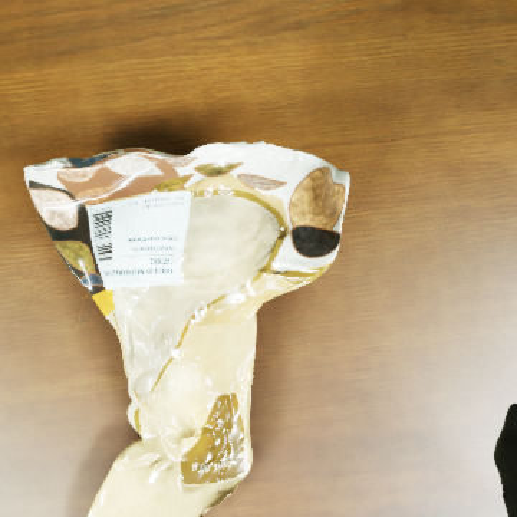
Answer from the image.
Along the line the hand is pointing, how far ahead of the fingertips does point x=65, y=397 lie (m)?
roughly 0.12 meters
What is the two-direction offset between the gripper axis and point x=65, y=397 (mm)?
left by 84 millimeters, down by 93 millimeters
